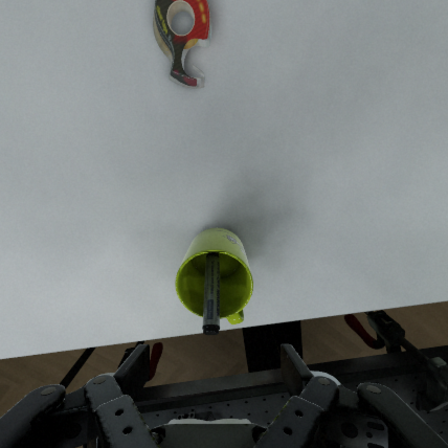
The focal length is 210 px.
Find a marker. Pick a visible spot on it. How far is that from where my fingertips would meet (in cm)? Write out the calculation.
Where the fingertips would meet: pixel (215, 351), depth ≈ 15.1 cm
Marker: pixel (211, 314), depth ≈ 22.4 cm
Forward = object depth − fingertip depth = 22.4 − 15.1 = 7.3 cm
Right of the fingertips ≈ -0.6 cm
Down from the fingertips ≈ -0.1 cm
Distance = √(forward² + right² + down²) = √(7.3² + (-0.6)² + (-0.1)²) = 7.3 cm
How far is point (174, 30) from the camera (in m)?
0.23
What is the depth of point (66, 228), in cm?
30.5
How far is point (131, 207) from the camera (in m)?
0.29
